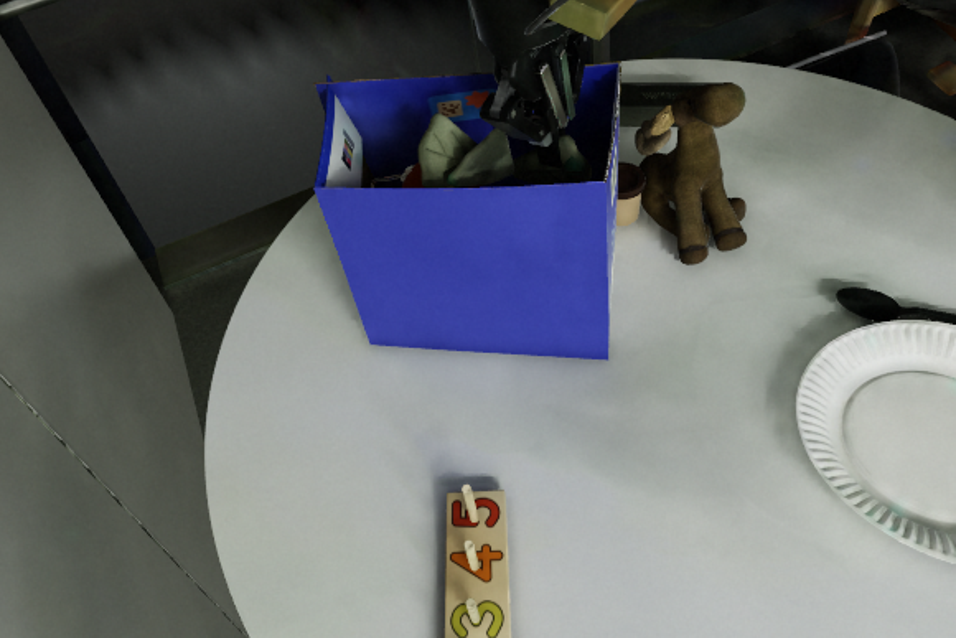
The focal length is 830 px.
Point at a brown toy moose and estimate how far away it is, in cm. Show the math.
Pixel: (699, 106)
Endpoints: (690, 89), (690, 265)
Size in the image = 265 - 89 = 176 px
Physical size ~ 17.6 cm
Depth = focal length * physical size / size in the image = 830 * 17.6 / 176 = 83.0 cm
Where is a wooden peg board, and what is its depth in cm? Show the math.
Pixel: (483, 586)
Endpoints: (445, 561), (507, 561)
Size in the image = 507 - 445 = 62 px
Physical size ~ 5.0 cm
Depth = focal length * physical size / size in the image = 830 * 5.0 / 62 = 66.9 cm
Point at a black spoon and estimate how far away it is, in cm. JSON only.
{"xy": [859, 299], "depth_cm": 79.2}
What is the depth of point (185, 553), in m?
1.50
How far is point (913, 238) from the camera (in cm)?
83.7
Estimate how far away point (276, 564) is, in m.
0.71
